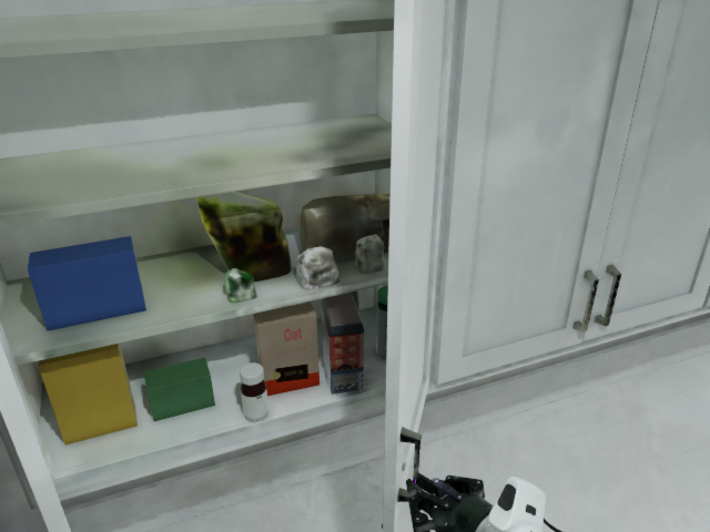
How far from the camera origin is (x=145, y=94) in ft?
3.56

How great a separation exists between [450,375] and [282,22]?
0.78m

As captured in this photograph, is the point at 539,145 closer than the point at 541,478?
Yes

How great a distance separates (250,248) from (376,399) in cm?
42.5

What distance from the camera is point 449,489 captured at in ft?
2.90

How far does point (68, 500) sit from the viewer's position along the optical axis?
145.5cm

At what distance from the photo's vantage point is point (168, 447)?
1114mm

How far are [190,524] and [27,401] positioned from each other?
2.588 ft

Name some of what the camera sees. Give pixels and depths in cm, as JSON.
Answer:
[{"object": "cupboard door", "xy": [426, 160], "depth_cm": 87.0}, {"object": "food container", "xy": [340, 357], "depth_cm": 118.9}]

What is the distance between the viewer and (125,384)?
3.633 ft

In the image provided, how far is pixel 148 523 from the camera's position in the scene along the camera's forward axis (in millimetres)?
1567

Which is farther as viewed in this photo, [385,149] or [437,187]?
[385,149]

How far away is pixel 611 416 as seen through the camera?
193.4cm

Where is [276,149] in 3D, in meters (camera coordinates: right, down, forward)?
(-0.141, -0.210, 1.079)

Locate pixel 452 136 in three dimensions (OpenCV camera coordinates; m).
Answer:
(0.166, -0.221, 1.025)

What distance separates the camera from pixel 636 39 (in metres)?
1.06

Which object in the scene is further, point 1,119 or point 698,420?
point 698,420

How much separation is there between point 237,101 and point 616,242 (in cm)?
84.1
